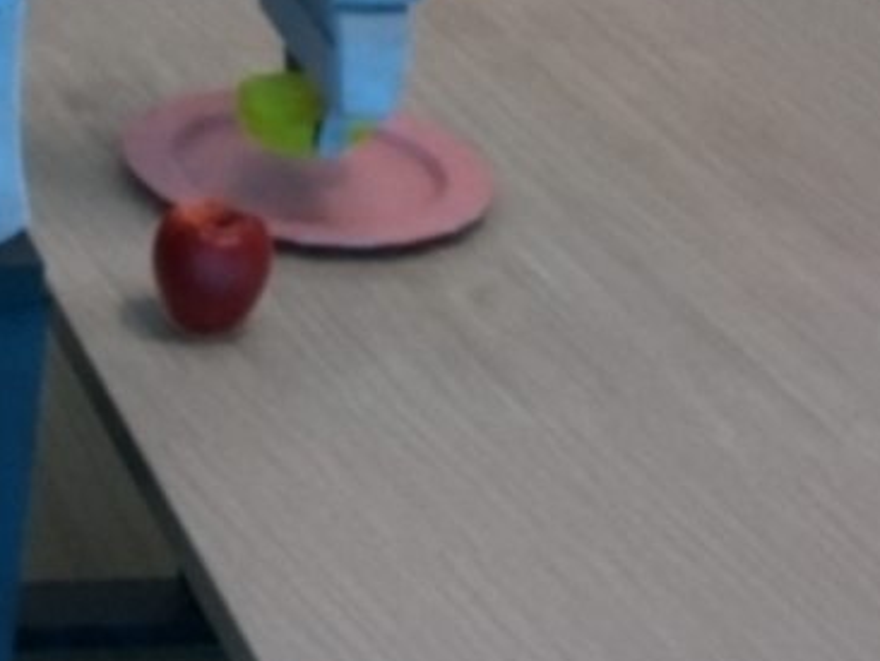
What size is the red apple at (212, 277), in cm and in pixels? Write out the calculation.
Actual size ≈ 8.4 cm
Edges: (212, 200), (212, 335)
Apparent size = 335 - 200 = 135 px
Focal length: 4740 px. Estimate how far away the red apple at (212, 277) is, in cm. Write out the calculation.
Depth = focal length · actual size / apparent size = 4740 · 8.4 / 135 = 294.9 cm
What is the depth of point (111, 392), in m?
2.821
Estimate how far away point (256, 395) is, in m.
2.843
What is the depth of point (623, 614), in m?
2.657
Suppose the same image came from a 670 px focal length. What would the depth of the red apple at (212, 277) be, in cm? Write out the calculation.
Depth = focal length · actual size / apparent size = 670 · 8.4 / 135 = 41.7 cm
